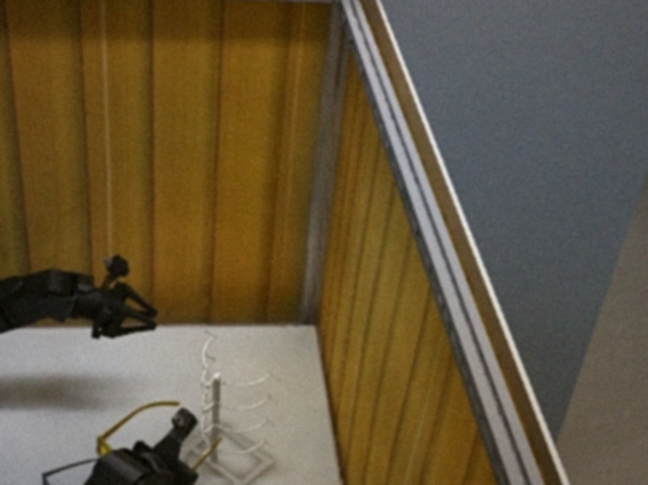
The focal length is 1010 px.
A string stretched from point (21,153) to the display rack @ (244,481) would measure 2.3 ft.
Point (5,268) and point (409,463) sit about 3.4 ft from each other.
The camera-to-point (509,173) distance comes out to 6.7 ft.
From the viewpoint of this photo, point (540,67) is 6.3 ft away.
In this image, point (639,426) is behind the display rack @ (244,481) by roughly 4.0 ft.
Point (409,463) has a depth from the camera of 4.3 ft.
